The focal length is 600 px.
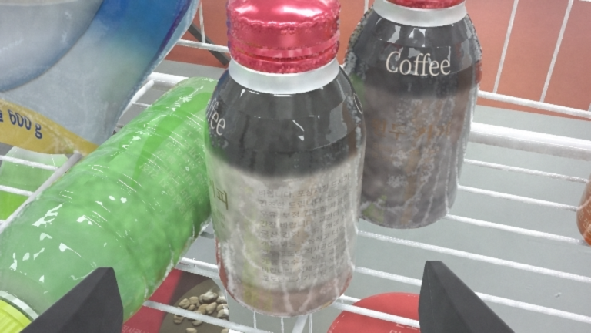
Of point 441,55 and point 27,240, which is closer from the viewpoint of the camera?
point 27,240

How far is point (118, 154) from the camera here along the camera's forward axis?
0.243 m

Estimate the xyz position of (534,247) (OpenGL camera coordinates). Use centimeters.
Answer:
(47.2, -15.9, -117.9)

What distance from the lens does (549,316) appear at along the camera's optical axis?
3.428ft

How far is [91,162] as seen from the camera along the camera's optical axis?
0.241 metres

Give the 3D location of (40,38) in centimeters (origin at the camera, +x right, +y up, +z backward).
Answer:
(-12.5, 6.3, -29.1)

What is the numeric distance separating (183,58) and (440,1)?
5.408 feet

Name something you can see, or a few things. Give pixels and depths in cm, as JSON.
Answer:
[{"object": "bottle", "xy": [276, 246], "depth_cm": 22.2}, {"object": "snack rack", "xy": [499, 138], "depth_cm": 35.9}]

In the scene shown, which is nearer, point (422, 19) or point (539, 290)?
point (422, 19)

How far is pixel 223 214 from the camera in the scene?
22.6 centimetres

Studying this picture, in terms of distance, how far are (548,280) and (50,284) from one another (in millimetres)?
1074

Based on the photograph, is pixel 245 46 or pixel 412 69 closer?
pixel 245 46

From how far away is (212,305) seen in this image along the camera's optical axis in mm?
429

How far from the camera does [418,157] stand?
26.3 cm

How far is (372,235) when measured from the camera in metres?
0.295

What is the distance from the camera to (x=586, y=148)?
0.347m

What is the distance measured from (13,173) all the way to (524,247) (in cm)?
98.6

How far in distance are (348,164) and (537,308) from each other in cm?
11.7
